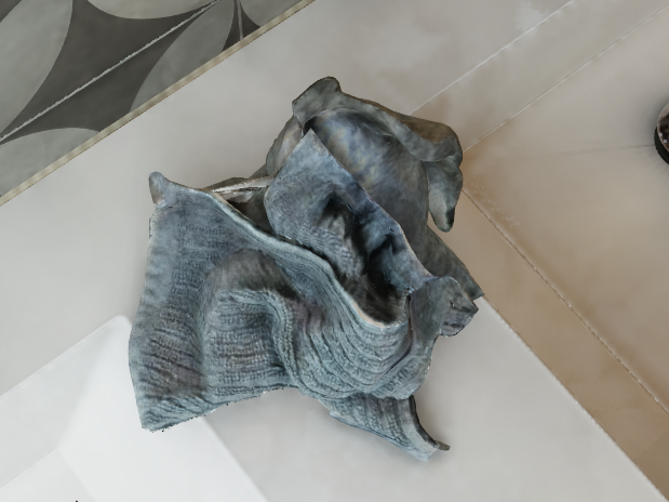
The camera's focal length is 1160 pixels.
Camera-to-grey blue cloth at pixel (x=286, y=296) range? Approximately 0.697 metres
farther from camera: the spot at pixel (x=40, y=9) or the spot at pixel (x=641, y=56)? The spot at pixel (x=641, y=56)
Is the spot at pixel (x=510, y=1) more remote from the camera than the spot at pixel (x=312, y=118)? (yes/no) Yes
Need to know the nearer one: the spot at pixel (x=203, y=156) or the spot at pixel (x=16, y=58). The spot at pixel (x=16, y=58)
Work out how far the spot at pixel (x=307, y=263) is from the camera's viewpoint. Approximately 0.690 metres
